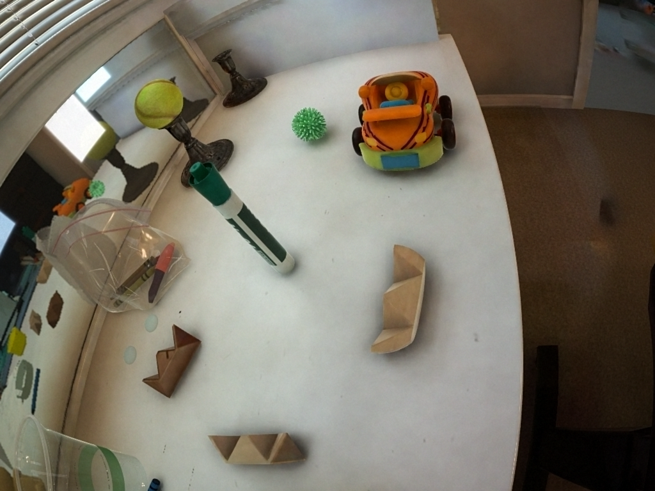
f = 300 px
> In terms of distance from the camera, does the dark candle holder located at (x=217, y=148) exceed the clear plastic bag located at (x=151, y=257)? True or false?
True.
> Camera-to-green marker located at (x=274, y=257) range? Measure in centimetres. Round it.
23 cm.
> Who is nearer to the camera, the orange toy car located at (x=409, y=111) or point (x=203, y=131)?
The orange toy car located at (x=409, y=111).
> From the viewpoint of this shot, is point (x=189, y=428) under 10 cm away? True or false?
False.
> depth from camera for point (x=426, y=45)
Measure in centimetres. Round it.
39 cm.
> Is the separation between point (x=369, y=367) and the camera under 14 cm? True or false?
False.
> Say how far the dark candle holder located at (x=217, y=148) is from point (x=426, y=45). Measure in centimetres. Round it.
36 cm.
